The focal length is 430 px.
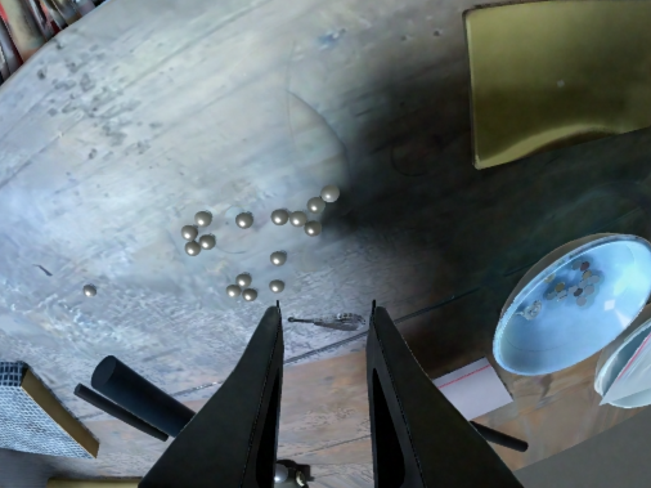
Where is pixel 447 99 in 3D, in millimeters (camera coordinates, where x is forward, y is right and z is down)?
(132, 41, -47)

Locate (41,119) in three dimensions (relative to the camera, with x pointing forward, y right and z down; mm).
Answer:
(121, -98, -42)

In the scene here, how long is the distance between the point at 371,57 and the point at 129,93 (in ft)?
0.254

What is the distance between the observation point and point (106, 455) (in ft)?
0.938

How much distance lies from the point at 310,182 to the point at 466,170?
0.058m

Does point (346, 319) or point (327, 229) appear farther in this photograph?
point (327, 229)

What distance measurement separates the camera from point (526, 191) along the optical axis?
15.9 cm

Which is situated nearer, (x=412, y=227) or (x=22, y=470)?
(x=412, y=227)

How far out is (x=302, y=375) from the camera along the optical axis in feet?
0.726

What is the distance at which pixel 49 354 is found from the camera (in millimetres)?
200

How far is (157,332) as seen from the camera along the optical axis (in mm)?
192

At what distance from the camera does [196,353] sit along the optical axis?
203 millimetres

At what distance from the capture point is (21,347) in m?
0.196

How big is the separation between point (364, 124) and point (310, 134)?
1.8 centimetres

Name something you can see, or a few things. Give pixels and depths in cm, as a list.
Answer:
- pale blue dish [543, 337]: 20.2 cm
- olive-yellow sheet [551, 61]: 12.1 cm

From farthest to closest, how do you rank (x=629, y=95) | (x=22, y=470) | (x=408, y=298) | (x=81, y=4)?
(x=22, y=470)
(x=81, y=4)
(x=408, y=298)
(x=629, y=95)

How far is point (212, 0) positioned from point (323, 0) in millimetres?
32

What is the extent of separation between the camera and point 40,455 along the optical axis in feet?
0.967
